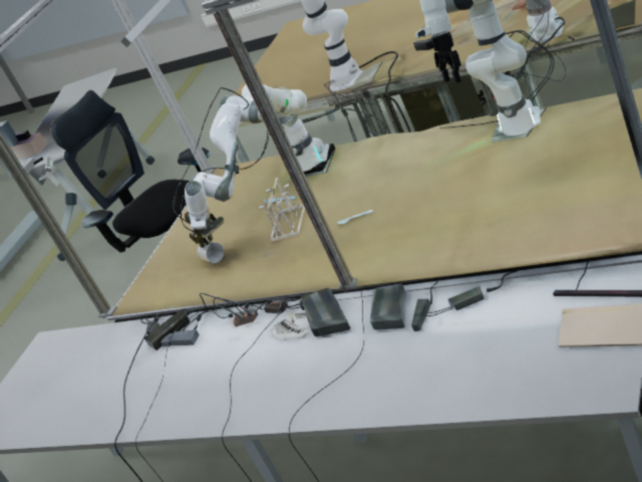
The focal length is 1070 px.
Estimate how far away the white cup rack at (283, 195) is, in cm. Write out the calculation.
Actual size ≈ 24.8 cm
Edges: (273, 184), (291, 235)
Apparent size = √((291 − 273)² + (235 − 184)²) = 54 px
Depth = focal length × actual size ÷ apparent size = 1070 × 24.8 ÷ 54 = 491.4 cm
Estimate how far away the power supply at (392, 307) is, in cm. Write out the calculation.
Actual size ≈ 13.1 cm
Edges: (371, 307), (405, 307)
Apparent size = 405 − 371 = 34 px
Depth = focal length × actual size ÷ apparent size = 1070 × 13.1 ÷ 34 = 412.3 cm
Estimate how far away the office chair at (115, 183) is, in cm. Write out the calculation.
Actual size ≈ 87.9 cm
Edges: (52, 121), (164, 232)
Apparent size = √((164 − 52)² + (232 − 121)²) = 158 px
Depth = focal length × actual size ÷ apparent size = 1070 × 87.9 ÷ 158 = 595.3 cm
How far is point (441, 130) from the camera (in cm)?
491.1
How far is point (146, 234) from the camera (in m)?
5.976
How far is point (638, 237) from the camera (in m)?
3.677
